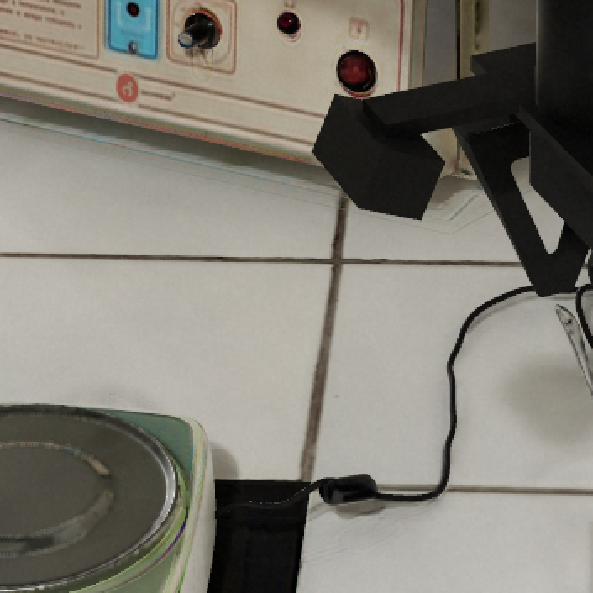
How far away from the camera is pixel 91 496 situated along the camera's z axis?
1174 millimetres

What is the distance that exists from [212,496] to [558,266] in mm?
269

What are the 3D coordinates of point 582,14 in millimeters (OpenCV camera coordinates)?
(93, -92, 894)

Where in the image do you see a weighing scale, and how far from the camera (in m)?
[26, 472], 1.190 m

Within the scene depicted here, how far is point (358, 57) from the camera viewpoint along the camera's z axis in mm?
1440

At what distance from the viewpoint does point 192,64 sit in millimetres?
1493

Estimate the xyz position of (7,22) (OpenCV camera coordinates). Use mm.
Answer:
(-161, -153, 1540)

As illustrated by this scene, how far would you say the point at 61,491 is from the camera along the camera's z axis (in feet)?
3.863

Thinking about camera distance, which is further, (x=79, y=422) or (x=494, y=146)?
(x=79, y=422)

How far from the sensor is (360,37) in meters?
1.438

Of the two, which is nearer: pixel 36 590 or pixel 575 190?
pixel 575 190

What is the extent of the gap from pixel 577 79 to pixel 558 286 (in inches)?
5.24

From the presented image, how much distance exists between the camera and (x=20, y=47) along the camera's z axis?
1.542m

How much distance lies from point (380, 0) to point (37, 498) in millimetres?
378

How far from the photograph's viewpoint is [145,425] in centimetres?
123.6

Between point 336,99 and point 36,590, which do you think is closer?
point 336,99

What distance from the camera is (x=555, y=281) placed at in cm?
102.0

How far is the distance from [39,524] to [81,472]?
0.040m

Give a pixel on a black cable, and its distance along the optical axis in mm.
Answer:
[345,488], 1238 mm
